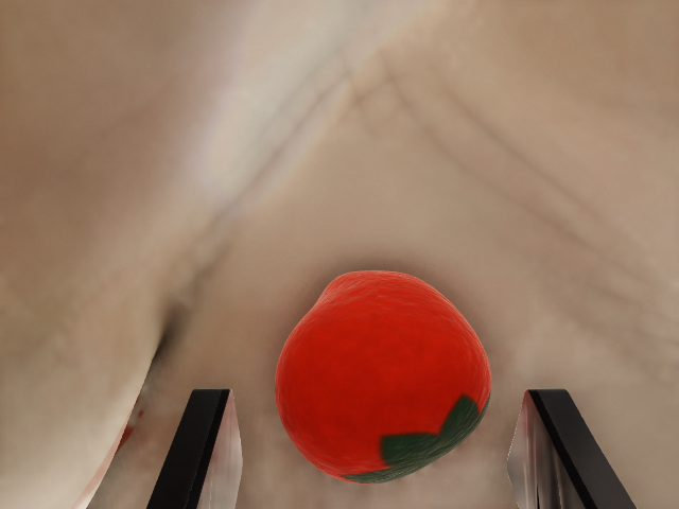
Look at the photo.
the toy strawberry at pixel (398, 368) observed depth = 7 centimetres
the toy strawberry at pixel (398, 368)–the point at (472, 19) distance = 6 centimetres
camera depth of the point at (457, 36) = 9 centimetres
